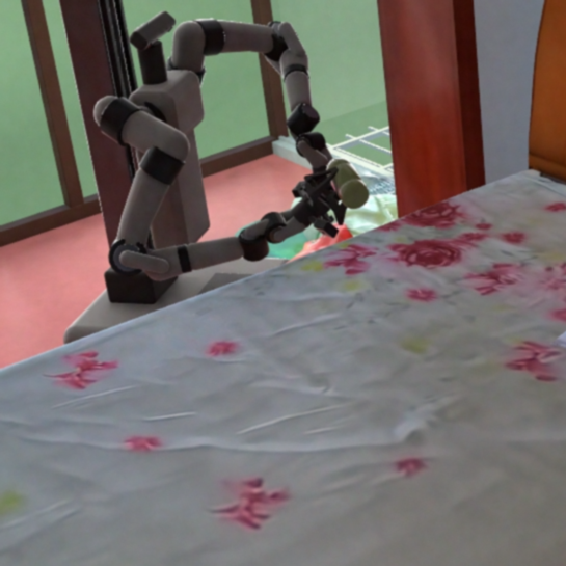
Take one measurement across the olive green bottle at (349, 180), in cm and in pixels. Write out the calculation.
Real span ≈ 6.3 cm
Edge pixels: (335, 190), (359, 175)
Span in the image = √((359 - 335)² + (190 - 175)²) = 28 px
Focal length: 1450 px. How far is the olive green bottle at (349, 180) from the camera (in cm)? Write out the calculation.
Distance = focal length × real span / span in the image = 1450 × 6.3 / 28 = 326.2 cm
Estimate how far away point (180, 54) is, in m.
3.446
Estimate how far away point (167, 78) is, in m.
3.373
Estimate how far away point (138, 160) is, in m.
3.402
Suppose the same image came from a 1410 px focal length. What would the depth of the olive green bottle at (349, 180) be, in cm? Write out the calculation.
Distance = focal length × real span / span in the image = 1410 × 6.3 / 28 = 317.2 cm
